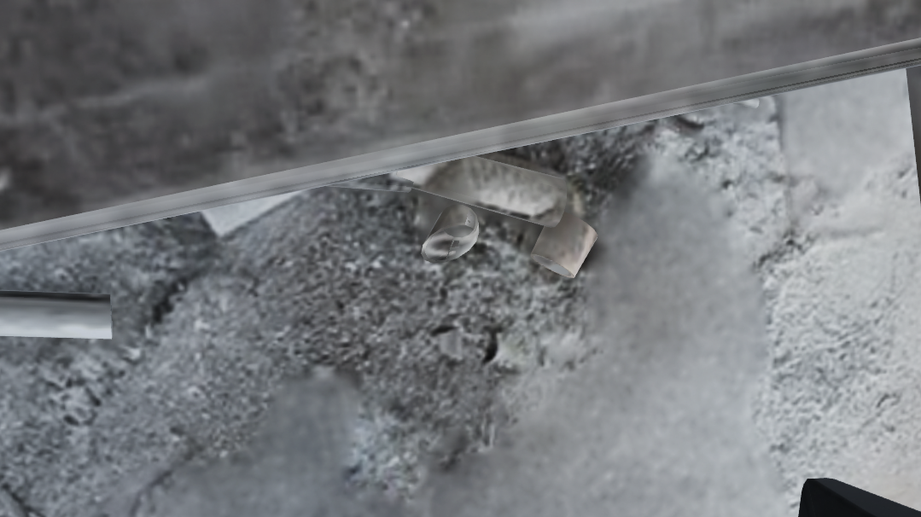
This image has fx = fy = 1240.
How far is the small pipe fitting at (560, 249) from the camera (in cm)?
98.8
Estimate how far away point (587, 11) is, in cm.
24.9
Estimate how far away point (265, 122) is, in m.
0.24
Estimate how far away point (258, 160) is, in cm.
24.1
